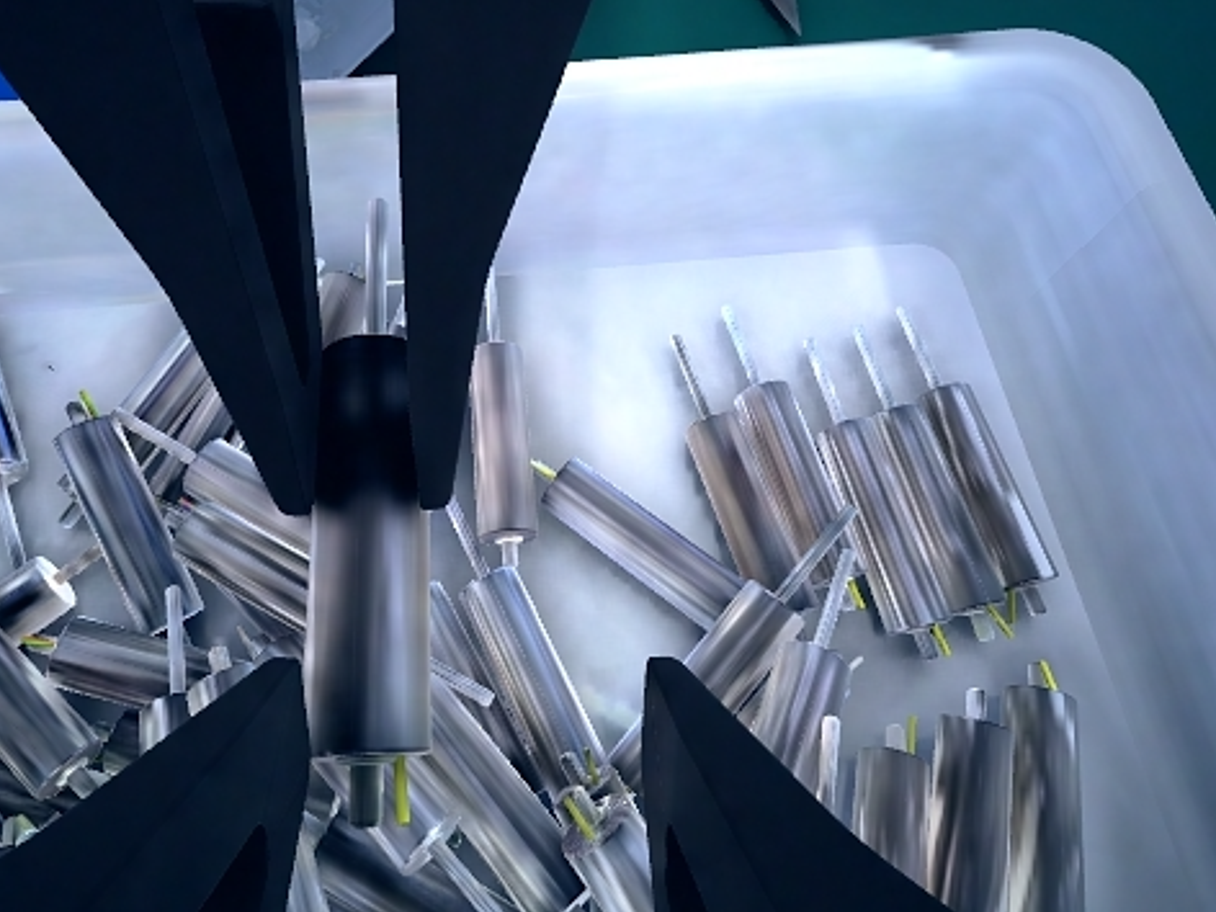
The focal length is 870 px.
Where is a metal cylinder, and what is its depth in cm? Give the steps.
Pixel: (374, 689)
Endpoints: (363, 319), (369, 826)
Size in pixels = √((369 - 363)² + (826 - 319)²) = 507 px
Actual size ≈ 5.9 cm
Distance = focal length · actual size / size in pixels = 870 · 5.9 / 507 = 10.1 cm
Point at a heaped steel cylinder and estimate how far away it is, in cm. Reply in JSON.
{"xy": [1026, 562], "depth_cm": 20.0}
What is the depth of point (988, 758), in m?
0.175
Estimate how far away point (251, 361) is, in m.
0.088
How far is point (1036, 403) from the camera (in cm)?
22.9
